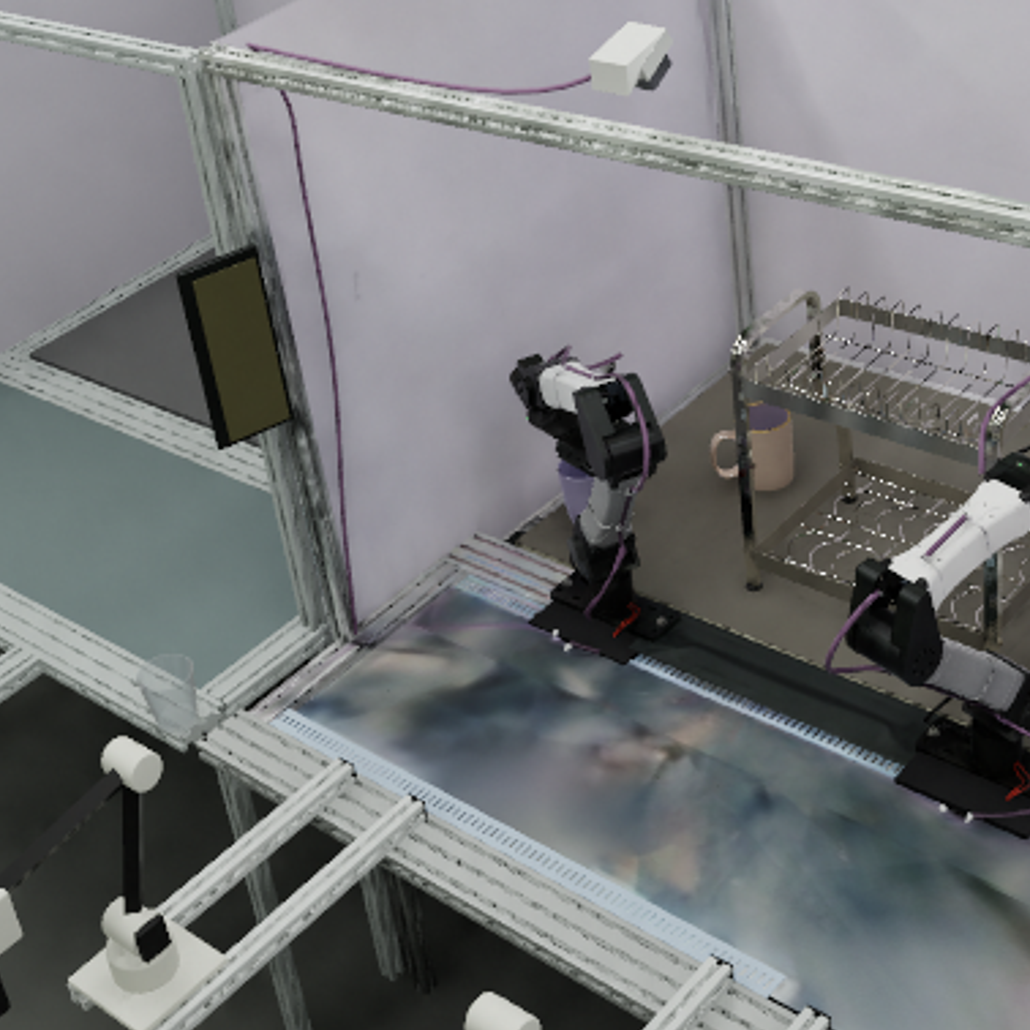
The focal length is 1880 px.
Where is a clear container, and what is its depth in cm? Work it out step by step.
Pixel: (178, 685)
Edge pixels: (163, 654), (171, 732)
Size in pixels = sqrt((171 - 163)^2 + (732 - 654)^2) = 78 px
Real size ≈ 11.2 cm
Depth = focal length * real size / size in pixels = 1880 * 11.2 / 78 = 269.9 cm
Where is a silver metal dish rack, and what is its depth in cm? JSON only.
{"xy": [753, 391], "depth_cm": 258.0}
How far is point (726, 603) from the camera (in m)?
2.75
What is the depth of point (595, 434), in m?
2.49
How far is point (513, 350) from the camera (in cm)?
299.1
